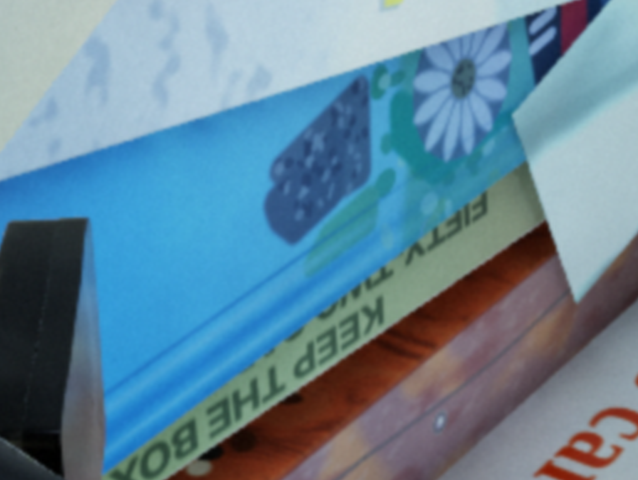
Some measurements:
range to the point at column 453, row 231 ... 34.3 centimeters
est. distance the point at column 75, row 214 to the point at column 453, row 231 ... 10.0 centimeters
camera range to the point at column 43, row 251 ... 14.9 centimeters
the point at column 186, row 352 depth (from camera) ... 28.8 centimeters
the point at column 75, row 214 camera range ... 26.1 centimeters
